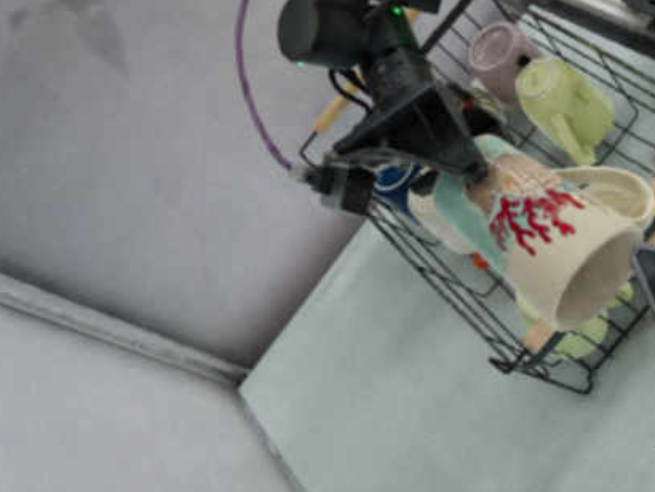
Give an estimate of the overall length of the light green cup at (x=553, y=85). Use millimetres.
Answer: It's 129 millimetres long.
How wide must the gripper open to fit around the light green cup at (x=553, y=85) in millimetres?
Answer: I'd estimate 78 millimetres.
